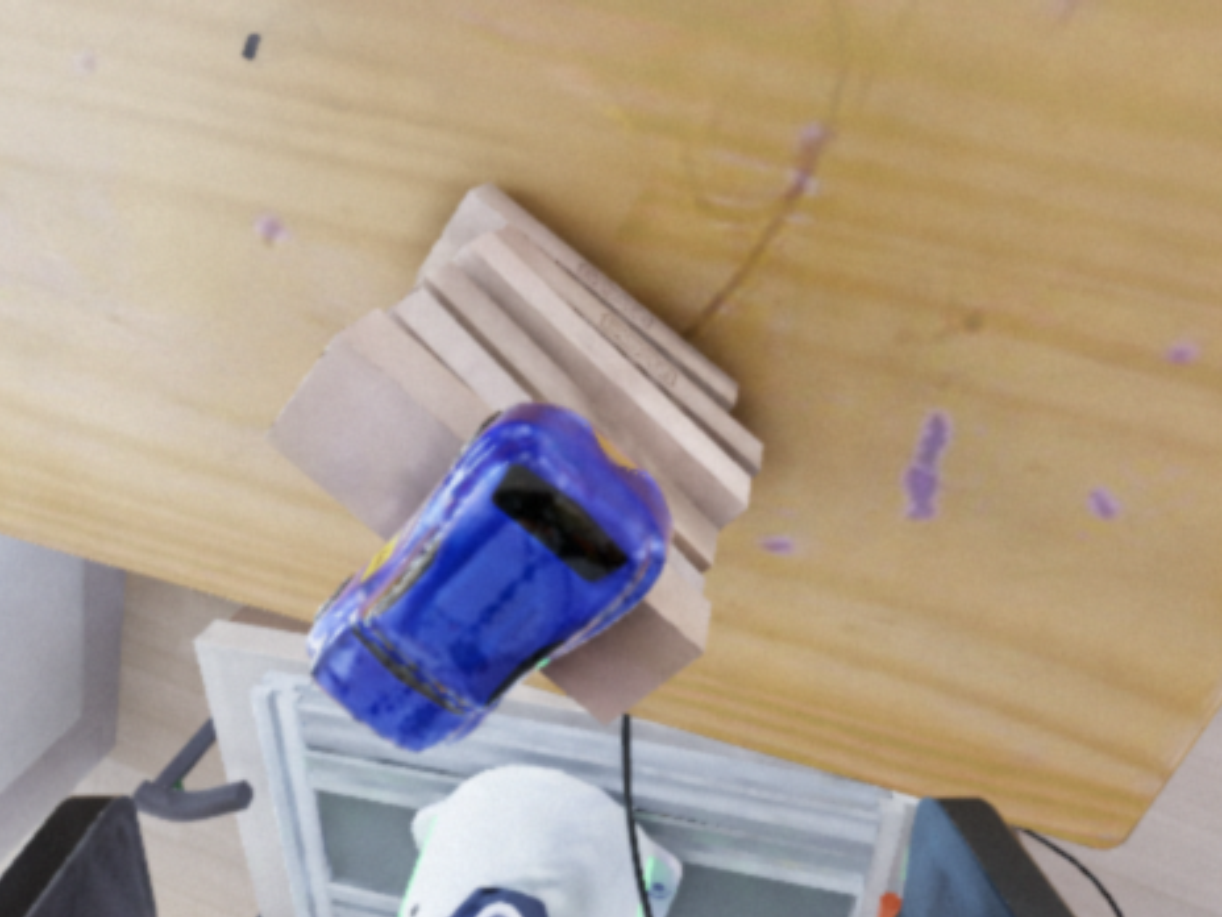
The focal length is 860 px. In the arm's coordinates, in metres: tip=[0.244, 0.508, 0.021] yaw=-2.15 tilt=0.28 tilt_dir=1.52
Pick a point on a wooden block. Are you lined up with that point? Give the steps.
Wooden block: pixel (728, 428)
Spot straight below the gripper: (587, 630)
Error right in the image ≈ 0.017 m
Error up in the image ≈ 0.011 m
Image right, in the arm's axes = (cos(yaw), sin(yaw)) = (cos(-2.15), sin(-2.15)) = (-0.547, -0.837)
Image up, in the arm's axes = (-sin(yaw), cos(yaw)) = (0.837, -0.547)
Move = error right × image right + error up × image up = 0.017 × (-0.547, -0.837) + 0.011 × (0.837, -0.547) = (0.000, -0.020) m
Goal = tip + move = (0.244, 0.508) + (0.000, -0.020) = (0.244, 0.488) m
Distance to move = √(0.000² + (-0.020)²) = 0.02000 m
Lined up (within 0.02 m)? 0.02000 ≥ 0.02, so no
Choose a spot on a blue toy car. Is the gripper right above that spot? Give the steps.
Blue toy car: pixel (538, 557)
Spot straight below the gripper: (587, 630)
Error right in the image ≈ -0.003 m
Error up in the image ≈ 0.025 m
Image right, in the arm's axes = (cos(yaw), sin(yaw)) = (cos(-2.15), sin(-2.15)) = (-0.547, -0.837)
Image up, in the arm's axes = (-sin(yaw), cos(yaw)) = (0.837, -0.547)
Move = error right × image right + error up × image up = -0.003 × (-0.547, -0.837) + 0.025 × (0.837, -0.547) = (0.023, -0.011) m
Goal = tip + move = (0.244, 0.508) + (0.023, -0.011) = (0.267, 0.497) m
Distance to move = √(0.023² + (-0.011)²) = 0.025 m
Lined up (within 0.02 m)? 0.025 ≥ 0.02, so no
